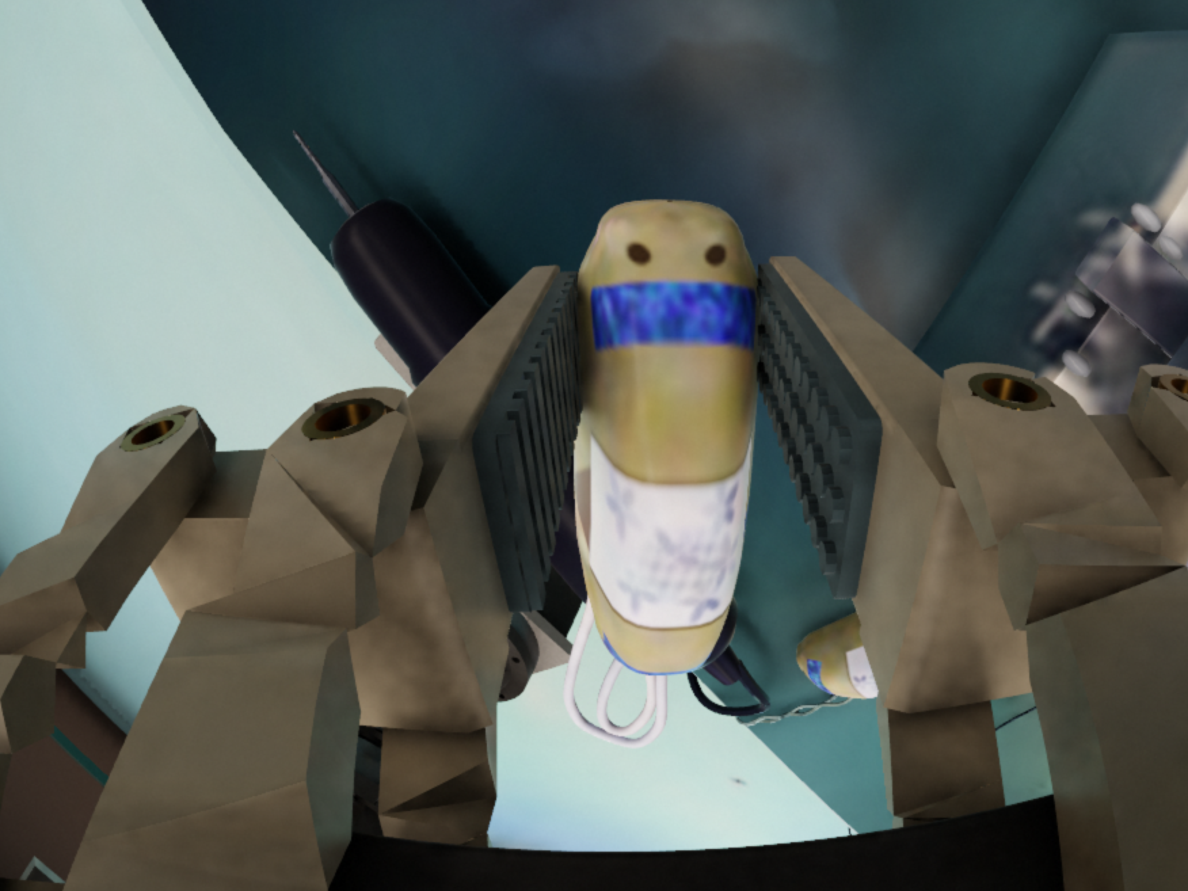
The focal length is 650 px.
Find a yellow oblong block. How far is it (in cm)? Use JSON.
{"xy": [678, 490], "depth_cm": 8.5}
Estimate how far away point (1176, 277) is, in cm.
9.4
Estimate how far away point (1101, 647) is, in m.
0.02
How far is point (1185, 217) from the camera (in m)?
0.09
